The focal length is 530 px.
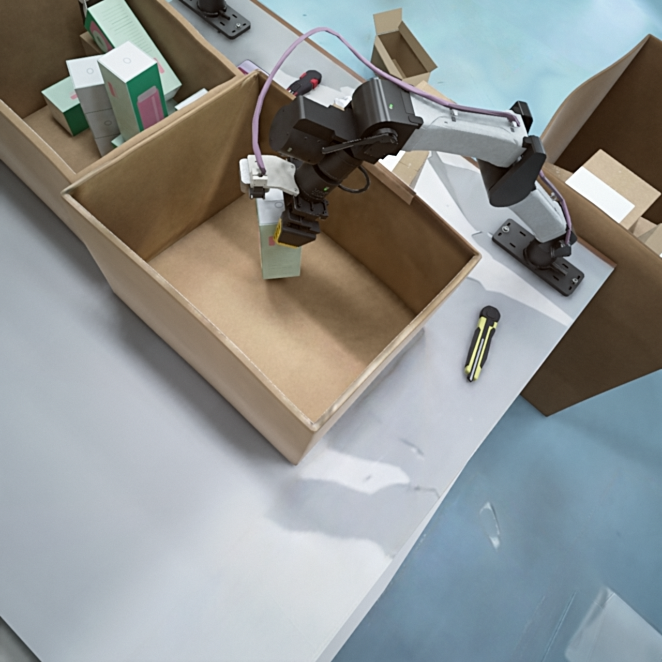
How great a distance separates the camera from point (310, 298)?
1.011 m

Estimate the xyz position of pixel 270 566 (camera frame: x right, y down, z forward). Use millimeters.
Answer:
(-96, 373, 848)

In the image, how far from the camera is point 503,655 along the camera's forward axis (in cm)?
150.2

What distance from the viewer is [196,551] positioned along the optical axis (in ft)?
2.767

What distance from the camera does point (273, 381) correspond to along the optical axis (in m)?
0.941

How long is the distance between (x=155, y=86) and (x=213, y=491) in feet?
2.242

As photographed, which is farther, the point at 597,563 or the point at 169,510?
the point at 597,563

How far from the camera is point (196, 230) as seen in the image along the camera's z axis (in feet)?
3.402

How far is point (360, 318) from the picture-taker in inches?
39.69

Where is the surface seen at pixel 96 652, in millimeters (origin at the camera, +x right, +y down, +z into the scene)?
(-341, 468, 777)

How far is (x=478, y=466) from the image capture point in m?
1.696

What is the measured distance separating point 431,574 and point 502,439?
481mm

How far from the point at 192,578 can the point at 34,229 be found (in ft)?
2.306

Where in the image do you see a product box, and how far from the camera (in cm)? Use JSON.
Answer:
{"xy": [125, 91], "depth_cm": 86.2}

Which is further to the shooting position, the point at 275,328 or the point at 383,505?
the point at 275,328

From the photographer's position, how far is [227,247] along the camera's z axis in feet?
3.382

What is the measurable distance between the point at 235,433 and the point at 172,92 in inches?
25.83

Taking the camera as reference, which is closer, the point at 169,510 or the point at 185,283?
the point at 169,510
